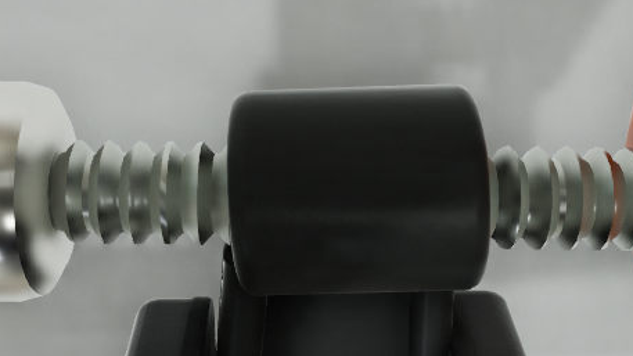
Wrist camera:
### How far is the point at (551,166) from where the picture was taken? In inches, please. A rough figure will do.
The depth is 3 inches.

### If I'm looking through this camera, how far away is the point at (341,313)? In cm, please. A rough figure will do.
Around 8 centimeters.

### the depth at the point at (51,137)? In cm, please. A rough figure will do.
7 centimeters from the camera.

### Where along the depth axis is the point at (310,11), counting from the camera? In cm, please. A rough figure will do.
The camera is 11 centimeters from the point at (310,11).

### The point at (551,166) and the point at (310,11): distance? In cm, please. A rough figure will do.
Approximately 5 centimeters.

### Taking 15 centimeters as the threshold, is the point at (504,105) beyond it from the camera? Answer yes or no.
No.

